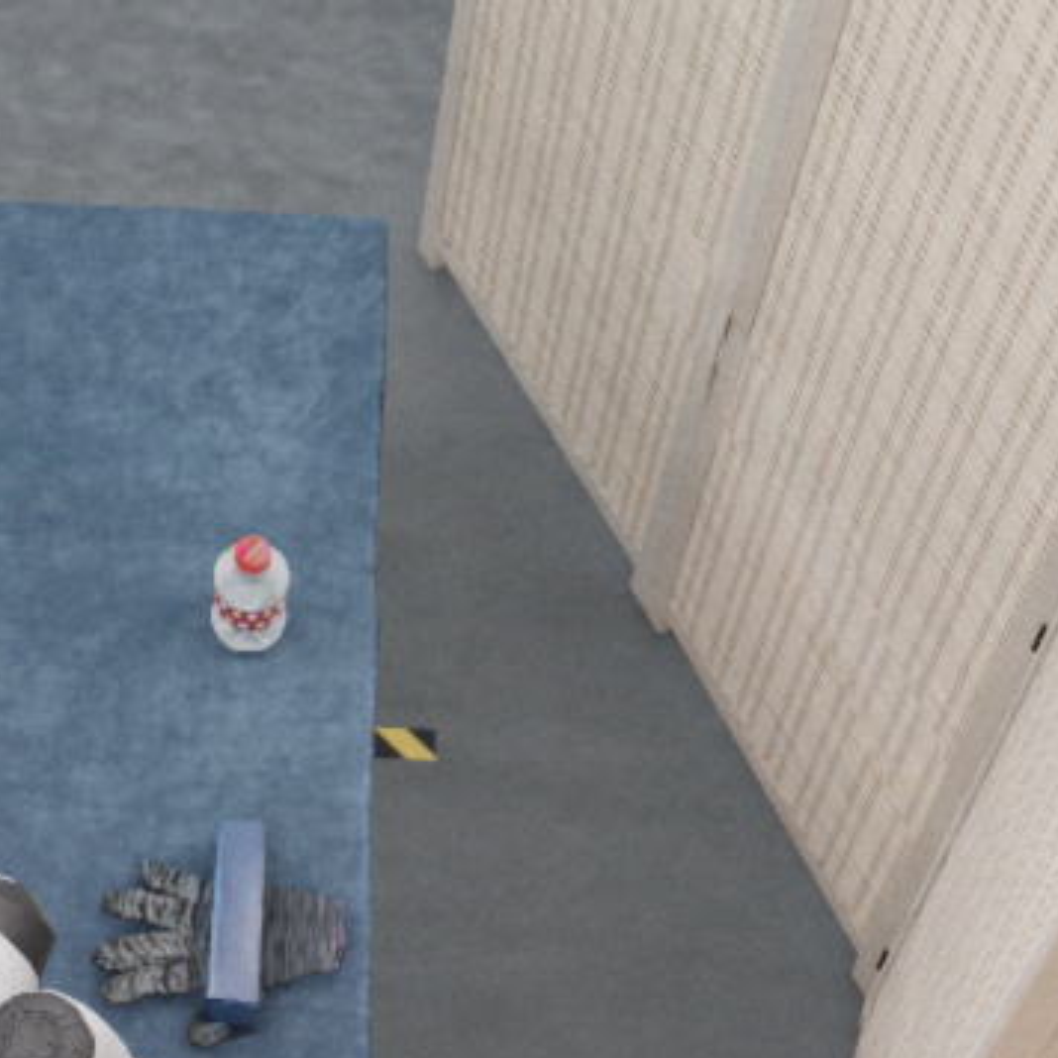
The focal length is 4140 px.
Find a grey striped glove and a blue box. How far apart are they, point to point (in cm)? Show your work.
Grey striped glove: pixel (182, 922), depth ~ 343.4 cm
Blue box: pixel (242, 958), depth ~ 337.4 cm
Gap in the image plane ~ 5.9 cm
Depth gap = 343.4 - 337.4 = 6.0 cm
Distance = sqrt(gap in the image plane**2 + depth gap**2) = sqrt(5.9**2 + 6.0**2) = 8.4 cm
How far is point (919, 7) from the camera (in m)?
3.23
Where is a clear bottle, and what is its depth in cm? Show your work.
Position in the image: (257, 604)
Edge pixels: (214, 595), (285, 600)
Size in pixels = sqrt((285 - 214)**2 + (600 - 595)**2) = 71 px
Real size ~ 6.0 cm
Distance from the camera = focal length * real size / size in pixels = 4140 * 6.0 / 71 = 349.9 cm
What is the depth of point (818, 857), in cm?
421.7
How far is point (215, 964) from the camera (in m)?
3.37
